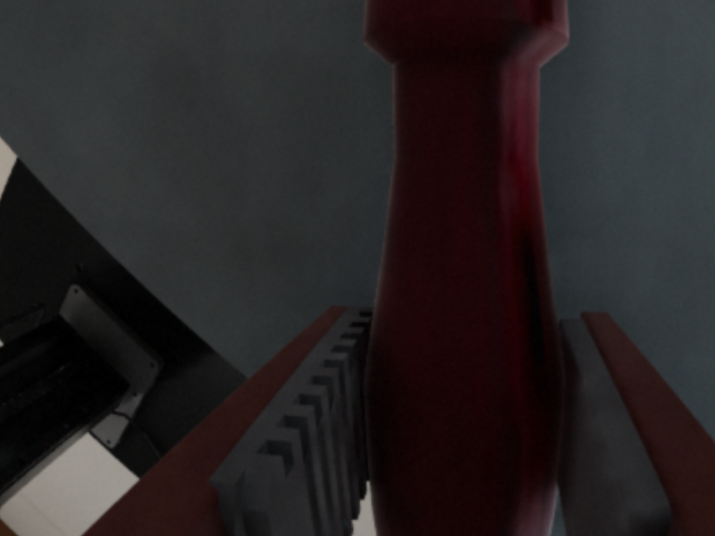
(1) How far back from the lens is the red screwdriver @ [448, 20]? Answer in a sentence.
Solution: The distance from the camera to the red screwdriver @ [448, 20] is 4.7 centimetres.
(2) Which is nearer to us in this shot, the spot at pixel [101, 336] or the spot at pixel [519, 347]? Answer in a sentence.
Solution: Of the spot at pixel [101, 336] and the spot at pixel [519, 347], nearest the camera position is the spot at pixel [519, 347].
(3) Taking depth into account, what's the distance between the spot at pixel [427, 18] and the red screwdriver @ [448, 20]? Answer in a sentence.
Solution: From the spot at pixel [427, 18] to the red screwdriver @ [448, 20] it is 0.2 centimetres.
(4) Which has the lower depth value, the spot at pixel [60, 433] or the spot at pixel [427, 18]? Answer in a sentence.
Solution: Checking the spot at pixel [60, 433] against the spot at pixel [427, 18], the one with less depth is the spot at pixel [427, 18].
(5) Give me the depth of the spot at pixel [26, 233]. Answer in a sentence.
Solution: The estimated depth of the spot at pixel [26, 233] from the camera is 71.2 centimetres.
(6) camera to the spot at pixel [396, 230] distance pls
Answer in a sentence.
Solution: From the viewpoint of this photo, the spot at pixel [396, 230] is 5.8 centimetres away.
